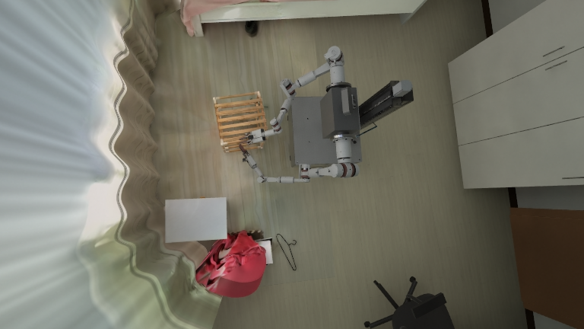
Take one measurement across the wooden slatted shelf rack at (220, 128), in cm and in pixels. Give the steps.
True span ≈ 33.6 cm
Edges: (218, 125), (265, 117)
Span in the image = √((265 − 218)² + (125 − 117)²) = 48 px
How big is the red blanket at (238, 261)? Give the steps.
True span ≈ 49.5 cm
Edges: (216, 293), (253, 240)
Span in the image = √((253 − 216)² + (293 − 240)²) = 65 px
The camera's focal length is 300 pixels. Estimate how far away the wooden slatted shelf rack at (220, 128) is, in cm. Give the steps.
Depth = focal length × true span ÷ span in the image = 300 × 33.6 ÷ 48 = 210.0 cm
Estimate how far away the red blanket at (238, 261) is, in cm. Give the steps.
Depth = focal length × true span ÷ span in the image = 300 × 49.5 ÷ 65 = 228.5 cm
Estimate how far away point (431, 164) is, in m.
2.976
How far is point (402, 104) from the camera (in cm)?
167.4
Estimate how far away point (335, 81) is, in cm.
189.7
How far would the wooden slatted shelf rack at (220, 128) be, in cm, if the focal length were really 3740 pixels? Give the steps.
Depth = focal length × true span ÷ span in the image = 3740 × 33.6 ÷ 48 = 2618.0 cm
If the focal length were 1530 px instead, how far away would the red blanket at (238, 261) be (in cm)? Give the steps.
Depth = focal length × true span ÷ span in the image = 1530 × 49.5 ÷ 65 = 1165.2 cm
